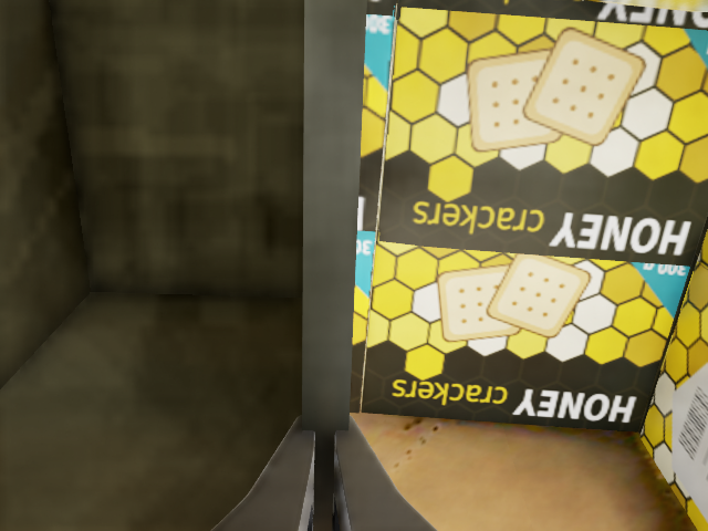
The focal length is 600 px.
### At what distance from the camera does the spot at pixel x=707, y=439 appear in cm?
25 centimetres

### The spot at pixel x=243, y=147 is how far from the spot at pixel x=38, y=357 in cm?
9 centimetres

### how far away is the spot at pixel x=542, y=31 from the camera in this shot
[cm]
23 centimetres

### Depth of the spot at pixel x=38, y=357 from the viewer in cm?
18 centimetres

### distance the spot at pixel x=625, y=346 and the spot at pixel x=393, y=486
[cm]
24 centimetres

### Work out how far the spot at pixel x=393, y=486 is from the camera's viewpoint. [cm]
8 centimetres

